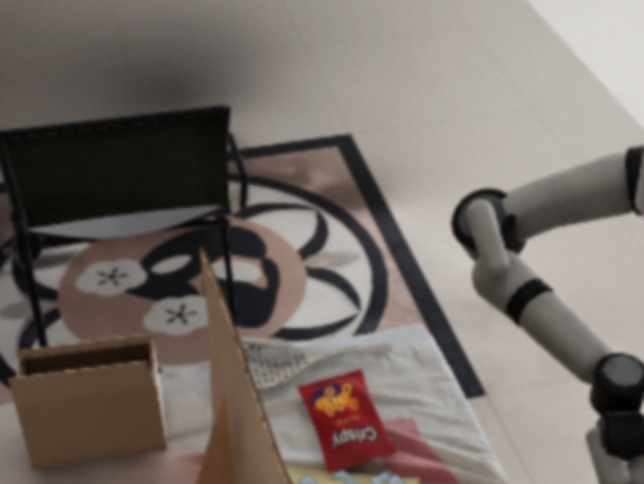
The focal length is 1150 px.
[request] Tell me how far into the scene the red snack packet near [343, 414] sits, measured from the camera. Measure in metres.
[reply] roughly 1.83 m
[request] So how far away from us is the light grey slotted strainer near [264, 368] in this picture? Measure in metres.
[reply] roughly 1.97 m
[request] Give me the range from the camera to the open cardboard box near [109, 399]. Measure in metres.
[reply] roughly 1.74 m
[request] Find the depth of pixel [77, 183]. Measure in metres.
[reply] roughly 2.43 m
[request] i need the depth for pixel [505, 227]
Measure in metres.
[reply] roughly 1.46 m
